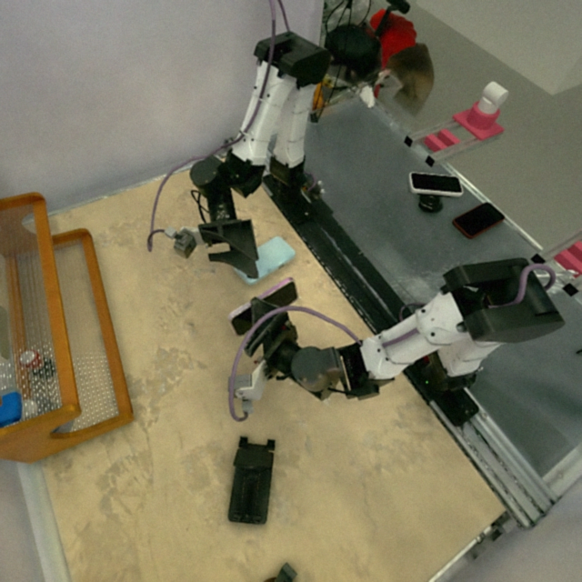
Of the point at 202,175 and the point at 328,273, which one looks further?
the point at 328,273

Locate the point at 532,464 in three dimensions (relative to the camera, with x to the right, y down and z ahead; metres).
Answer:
(0.477, 0.342, 0.722)

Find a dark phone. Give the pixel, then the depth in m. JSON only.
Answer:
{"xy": [464, 225], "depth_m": 1.012}

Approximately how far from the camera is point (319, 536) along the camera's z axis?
2.107 ft

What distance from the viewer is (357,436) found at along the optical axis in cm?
73.1

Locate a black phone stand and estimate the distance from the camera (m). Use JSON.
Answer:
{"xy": [247, 484], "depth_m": 0.623}

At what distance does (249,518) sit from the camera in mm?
624

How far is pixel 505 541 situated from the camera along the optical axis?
2.248 feet

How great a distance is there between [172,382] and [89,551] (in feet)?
0.987

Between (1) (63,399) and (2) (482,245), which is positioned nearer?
(1) (63,399)

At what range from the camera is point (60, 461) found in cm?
67.4

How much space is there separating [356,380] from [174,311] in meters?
0.465

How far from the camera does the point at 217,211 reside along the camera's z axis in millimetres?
749

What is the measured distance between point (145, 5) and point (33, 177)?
1.601 feet

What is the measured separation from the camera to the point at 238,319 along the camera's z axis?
68.7 centimetres

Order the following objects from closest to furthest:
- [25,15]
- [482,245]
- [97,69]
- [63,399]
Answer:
[63,399] → [25,15] → [97,69] → [482,245]

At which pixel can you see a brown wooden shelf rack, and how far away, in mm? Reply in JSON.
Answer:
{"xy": [58, 378], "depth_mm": 593}

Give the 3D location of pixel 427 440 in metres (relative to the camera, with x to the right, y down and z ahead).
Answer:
(0.276, 0.301, 0.736)

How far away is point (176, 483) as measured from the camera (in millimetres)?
669

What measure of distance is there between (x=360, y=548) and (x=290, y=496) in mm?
146
